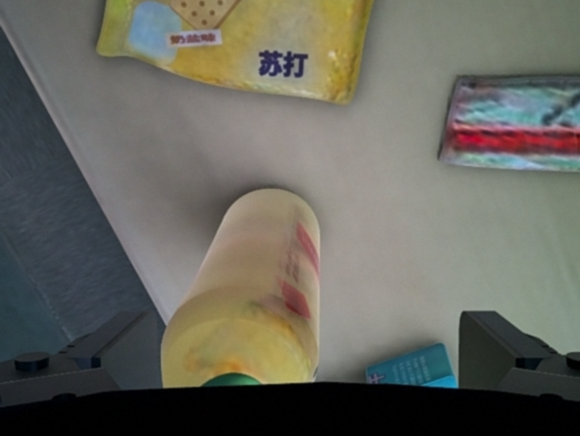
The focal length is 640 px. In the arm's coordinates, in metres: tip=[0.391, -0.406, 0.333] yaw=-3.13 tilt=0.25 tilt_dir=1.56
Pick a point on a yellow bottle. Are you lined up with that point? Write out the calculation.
Yellow bottle: pixel (241, 293)
Going straight down, the gripper lands at: (311, 122)
Offset right in the image ≈ -0.027 m
Offset up in the image ≈ -0.037 m
Image right, in the arm's axes = (cos(yaw), sin(yaw)) = (cos(-3.13), sin(-3.13)) = (-1.000, -0.012)
Image up, in the arm's axes = (-sin(yaw), cos(yaw)) = (0.012, -1.000)
Move = offset right × image right + offset up × image up = -0.027 × (-1.000, -0.012) + (-0.037) × (0.012, -1.000) = (0.027, 0.037) m
Target = tip + move = (0.391, -0.406) + (0.027, 0.037) = (0.418, -0.369) m
Distance to move = √(0.027² + 0.037²) = 0.046 m
Lined up (within 0.02 m)? 0.046 ≥ 0.02, so no
